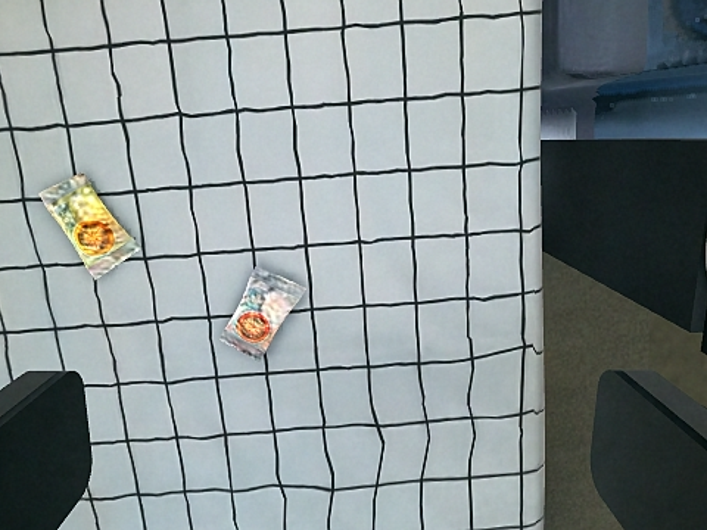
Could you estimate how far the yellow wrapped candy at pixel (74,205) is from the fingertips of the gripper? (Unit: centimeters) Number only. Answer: 33
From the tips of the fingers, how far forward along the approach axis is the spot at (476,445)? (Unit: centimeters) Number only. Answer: 29
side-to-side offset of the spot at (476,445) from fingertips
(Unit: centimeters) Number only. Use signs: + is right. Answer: 10
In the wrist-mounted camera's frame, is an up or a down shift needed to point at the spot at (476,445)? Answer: down
